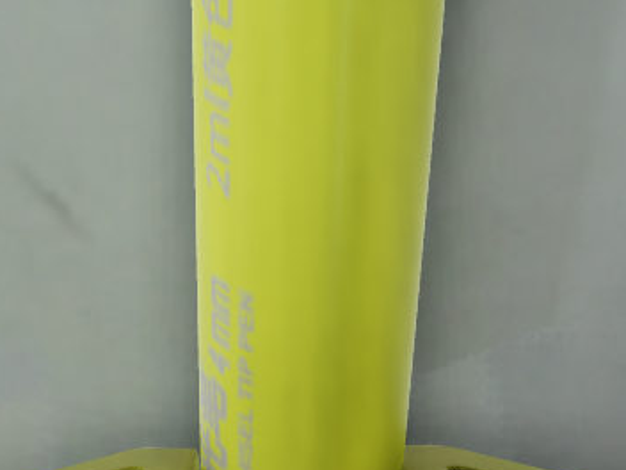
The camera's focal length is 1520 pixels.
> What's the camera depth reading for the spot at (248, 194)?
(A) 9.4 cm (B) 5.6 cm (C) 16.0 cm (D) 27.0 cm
A
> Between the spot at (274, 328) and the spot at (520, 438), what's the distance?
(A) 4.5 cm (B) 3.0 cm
A
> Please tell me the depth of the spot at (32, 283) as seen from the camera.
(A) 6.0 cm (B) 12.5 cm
B
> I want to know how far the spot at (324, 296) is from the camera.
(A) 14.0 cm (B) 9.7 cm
B
